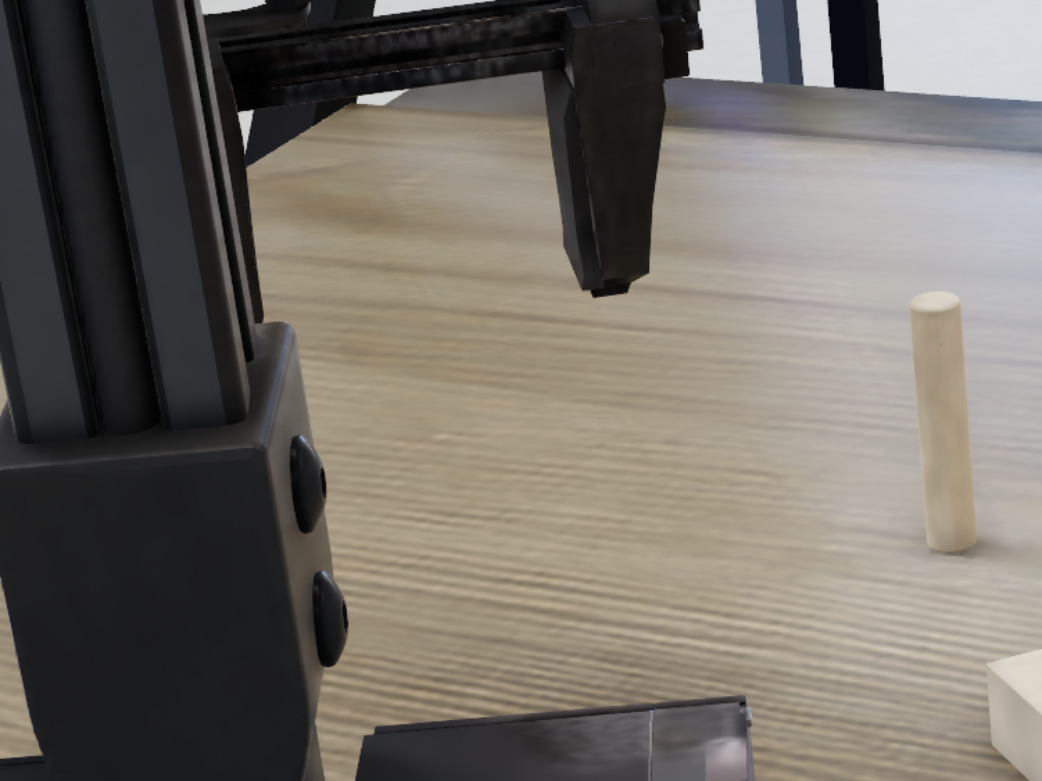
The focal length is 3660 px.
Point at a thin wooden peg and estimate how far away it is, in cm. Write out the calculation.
Pixel: (944, 346)
Endpoints: (933, 291), (952, 551)
Size in the image = √((952 − 933)² + (551 − 291)²) = 261 px
Real size ≈ 4.9 cm
Depth = focal length × real size ÷ size in the image = 3660 × 4.9 ÷ 261 = 68.7 cm
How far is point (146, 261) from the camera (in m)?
0.31
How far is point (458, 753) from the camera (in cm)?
35.2
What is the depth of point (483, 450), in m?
0.73
